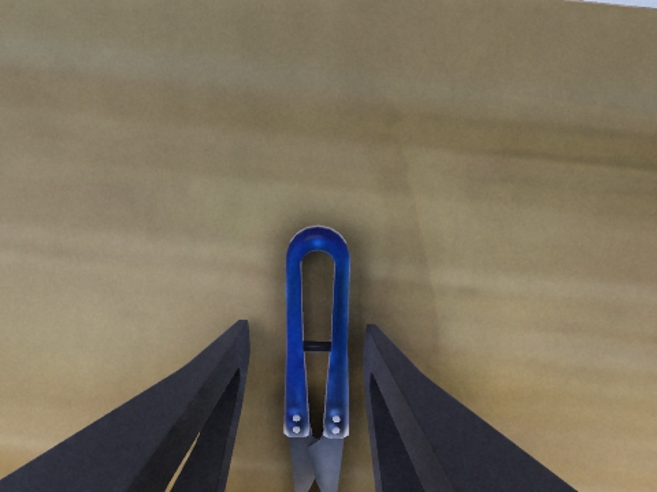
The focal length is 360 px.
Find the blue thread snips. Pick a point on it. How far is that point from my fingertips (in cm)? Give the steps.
Where the fingertips would meet: pixel (306, 337), depth ≈ 11.5 cm
Blue thread snips: pixel (311, 451), depth ≈ 12.7 cm
Ahead = object depth - fingertip depth = 12.7 - 11.5 = 1.2 cm
Right of the fingertips ≈ 0.1 cm
Down from the fingertips ≈ 4.4 cm
Total distance = sqrt(ahead^2 + right^2 + down^2) = sqrt(1.2^2 + 0.1^2 + 4.4^2) = 4.6 cm
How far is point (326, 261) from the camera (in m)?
0.118
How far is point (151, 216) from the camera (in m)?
0.116
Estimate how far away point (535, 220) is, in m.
0.113
